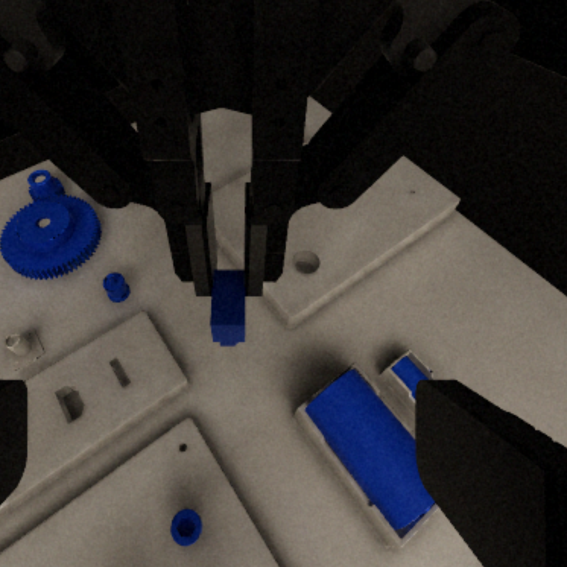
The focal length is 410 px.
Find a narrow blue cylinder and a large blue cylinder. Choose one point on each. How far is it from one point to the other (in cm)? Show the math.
Narrow blue cylinder: pixel (411, 376), depth: about 21.2 cm
Large blue cylinder: pixel (380, 473), depth: about 17.3 cm
Offset in the image plane: about 4.0 cm
Depth offset = 21.2 - 17.3 = 3.9 cm
Straight-line distance = sqrt(offset in the image plane^2 + depth offset^2) = sqrt(4.0^2 + 3.9^2) = 5.6 cm
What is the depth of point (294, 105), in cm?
9.2
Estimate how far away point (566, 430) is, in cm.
21.0
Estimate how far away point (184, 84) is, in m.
0.089
